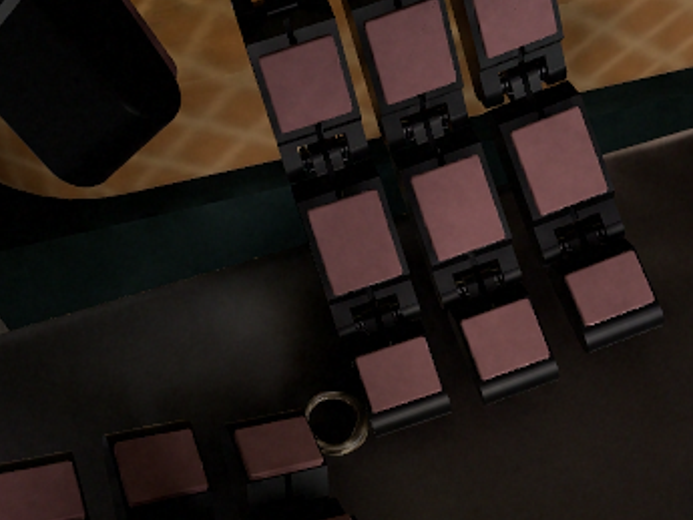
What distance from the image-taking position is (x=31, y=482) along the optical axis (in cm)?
27.4

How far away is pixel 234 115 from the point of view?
2.707 feet

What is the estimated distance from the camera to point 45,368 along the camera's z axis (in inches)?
13.30

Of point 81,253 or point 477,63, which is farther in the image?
point 81,253

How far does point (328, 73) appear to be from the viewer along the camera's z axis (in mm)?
299

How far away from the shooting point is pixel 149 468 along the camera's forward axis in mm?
286

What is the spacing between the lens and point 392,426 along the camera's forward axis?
317 mm

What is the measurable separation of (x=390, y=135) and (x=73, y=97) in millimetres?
175

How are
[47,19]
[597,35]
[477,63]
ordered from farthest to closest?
[597,35], [477,63], [47,19]

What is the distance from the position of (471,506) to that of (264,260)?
114 millimetres

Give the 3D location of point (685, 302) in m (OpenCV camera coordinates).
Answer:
(0.122, 0.015, 0.356)

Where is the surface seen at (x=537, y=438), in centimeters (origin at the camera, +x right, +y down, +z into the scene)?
(6.4, 6.0, 33.2)

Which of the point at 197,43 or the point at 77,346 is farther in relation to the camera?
the point at 197,43

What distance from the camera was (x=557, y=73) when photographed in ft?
1.062

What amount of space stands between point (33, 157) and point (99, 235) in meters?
0.112

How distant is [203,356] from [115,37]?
0.193m

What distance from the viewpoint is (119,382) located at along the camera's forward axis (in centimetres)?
33.6

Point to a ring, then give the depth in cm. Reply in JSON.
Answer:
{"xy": [352, 440], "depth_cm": 31.9}
